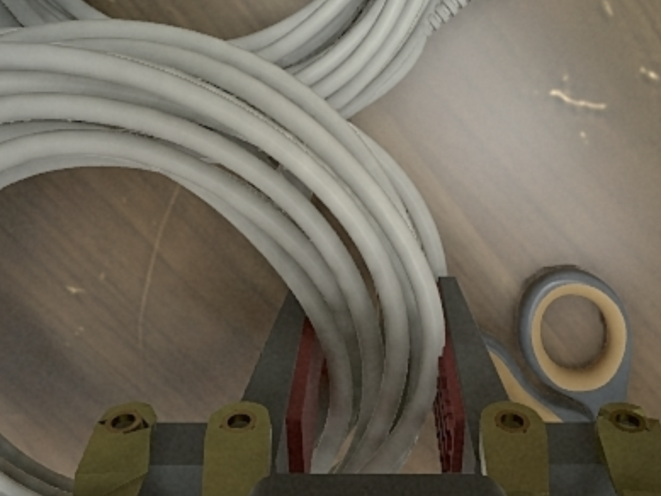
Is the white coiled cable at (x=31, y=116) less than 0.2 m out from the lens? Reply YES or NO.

YES

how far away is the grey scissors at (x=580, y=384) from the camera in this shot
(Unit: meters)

0.242 m

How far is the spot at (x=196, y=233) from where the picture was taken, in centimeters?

23.9 cm

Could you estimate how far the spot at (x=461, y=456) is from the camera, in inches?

4.8 in

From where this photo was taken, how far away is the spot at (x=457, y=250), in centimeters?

23.9 cm

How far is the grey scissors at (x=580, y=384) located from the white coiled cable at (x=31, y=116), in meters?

0.207 m

